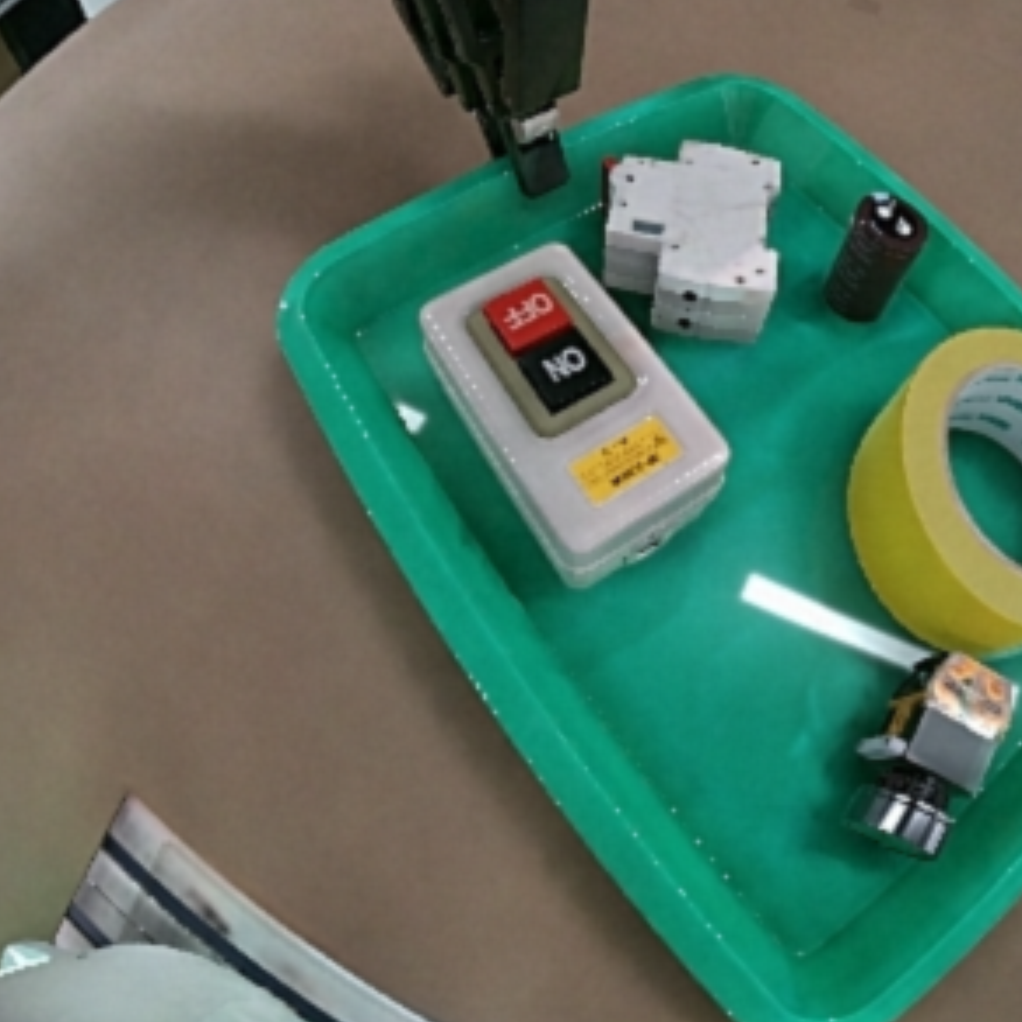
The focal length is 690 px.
**How much is the width of the white circuit breaker at (719, 190)? Round it.**
about 6 cm

**Tell me if the switch box at (631, 453) would slide into a 10 cm opening without touching the sides. (Y/N)**
Y

**In the actual world, the switch box at (631, 453) is how far from the yellow tape roll at (1020, 390)? Round it.**
about 15 cm

**How big is the switch box at (631, 453) along its longest side? Round it.**
about 10 cm

